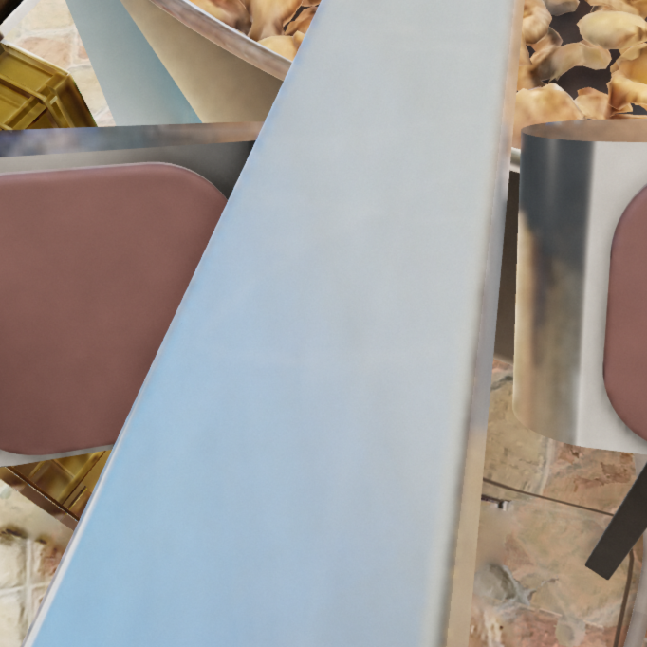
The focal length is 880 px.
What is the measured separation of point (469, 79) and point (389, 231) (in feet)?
0.076

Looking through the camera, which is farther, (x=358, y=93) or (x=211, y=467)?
(x=358, y=93)

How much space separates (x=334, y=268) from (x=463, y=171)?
0.58 inches

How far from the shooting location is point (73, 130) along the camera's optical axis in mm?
109

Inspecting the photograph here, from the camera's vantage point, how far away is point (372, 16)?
0.092 m

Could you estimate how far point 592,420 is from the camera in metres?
0.093

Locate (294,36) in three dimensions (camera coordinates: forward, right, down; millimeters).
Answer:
(373, -12, -121)

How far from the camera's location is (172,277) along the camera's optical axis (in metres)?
0.093

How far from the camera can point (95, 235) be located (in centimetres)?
9.0

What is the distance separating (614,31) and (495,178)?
32.6cm

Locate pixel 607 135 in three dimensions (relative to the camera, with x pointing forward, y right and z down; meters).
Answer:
(0.089, 0.029, -0.019)

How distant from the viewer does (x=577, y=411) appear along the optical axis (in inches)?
3.69

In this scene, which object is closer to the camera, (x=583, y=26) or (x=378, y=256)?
(x=378, y=256)

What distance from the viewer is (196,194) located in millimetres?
91

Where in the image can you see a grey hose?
(636, 632)

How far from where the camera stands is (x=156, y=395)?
0.055 m

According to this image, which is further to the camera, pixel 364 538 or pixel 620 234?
pixel 620 234

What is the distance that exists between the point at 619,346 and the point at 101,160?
2.19 inches
